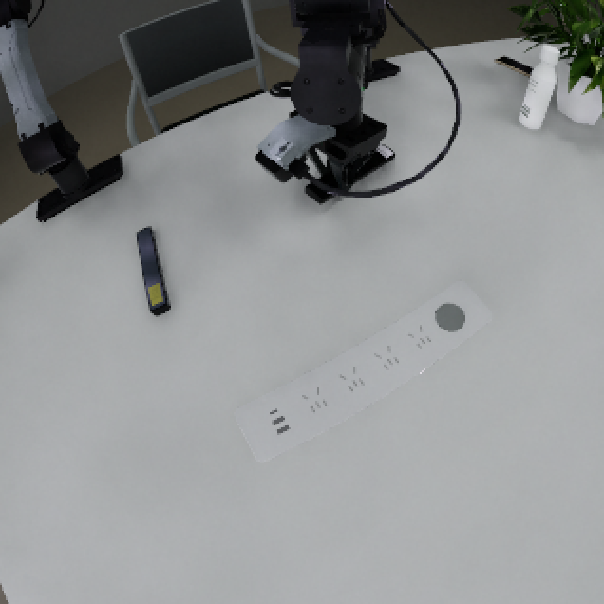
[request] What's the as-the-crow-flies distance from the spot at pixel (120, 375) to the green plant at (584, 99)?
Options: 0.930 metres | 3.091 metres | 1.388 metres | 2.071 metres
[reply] 0.930 metres
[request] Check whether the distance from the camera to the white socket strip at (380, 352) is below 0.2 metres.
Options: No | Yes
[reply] No
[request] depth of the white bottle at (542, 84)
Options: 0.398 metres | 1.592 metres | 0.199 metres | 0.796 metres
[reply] 0.398 metres
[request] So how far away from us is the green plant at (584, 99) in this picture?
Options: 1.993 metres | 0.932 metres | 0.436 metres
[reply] 0.436 metres
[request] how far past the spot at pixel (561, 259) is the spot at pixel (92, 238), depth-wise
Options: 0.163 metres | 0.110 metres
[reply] 0.110 metres
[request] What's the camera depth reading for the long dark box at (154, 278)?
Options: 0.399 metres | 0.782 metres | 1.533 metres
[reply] 0.399 metres
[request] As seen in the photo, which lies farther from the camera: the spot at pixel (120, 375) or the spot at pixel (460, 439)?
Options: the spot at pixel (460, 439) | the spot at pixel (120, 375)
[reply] the spot at pixel (120, 375)
